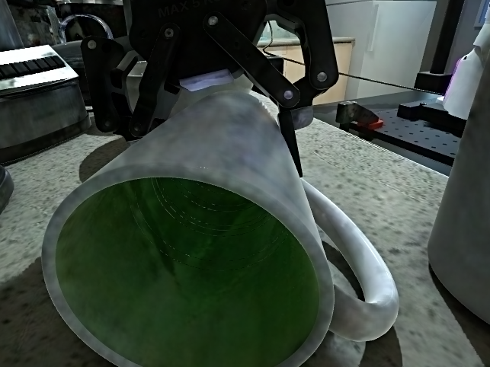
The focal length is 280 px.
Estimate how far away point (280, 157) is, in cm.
9.7
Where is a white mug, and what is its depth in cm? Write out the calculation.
Position in the image: (252, 265)
Opposite edges: (103, 357), (319, 192)
Span in the image = √((319 − 103)² + (357 − 192)²) = 272 px
Physical span ≈ 12.7 cm
Distance from the camera = focal length × physical span / span in the image = 280 × 12.7 / 272 = 13.1 cm
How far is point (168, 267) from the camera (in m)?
0.13
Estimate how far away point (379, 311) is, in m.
0.10
